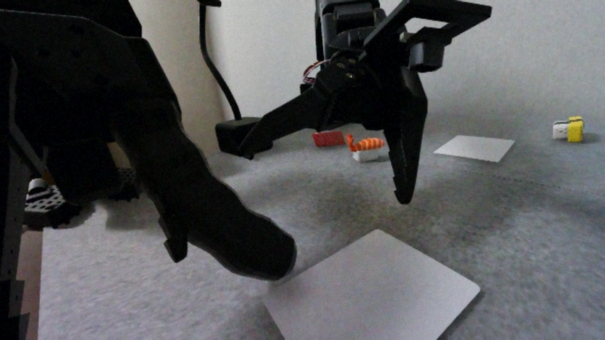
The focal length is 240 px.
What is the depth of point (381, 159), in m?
0.283
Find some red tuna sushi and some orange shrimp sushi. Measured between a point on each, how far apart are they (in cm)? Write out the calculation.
Red tuna sushi: pixel (336, 139), depth ≈ 34.1 cm
Orange shrimp sushi: pixel (369, 147), depth ≈ 27.1 cm
Difference across the image ≈ 3.4 cm
Depth difference = 34.1 - 27.1 = 7.0 cm
Straight-line distance = sqrt(difference across the image^2 + depth difference^2) = sqrt(3.4^2 + 7.0^2) = 7.8 cm
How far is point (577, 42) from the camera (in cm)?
35.2
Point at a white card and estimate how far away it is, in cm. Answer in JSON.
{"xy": [488, 145], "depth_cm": 28.2}
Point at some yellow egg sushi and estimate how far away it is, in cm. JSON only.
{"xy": [567, 129], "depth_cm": 27.5}
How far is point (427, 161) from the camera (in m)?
0.264
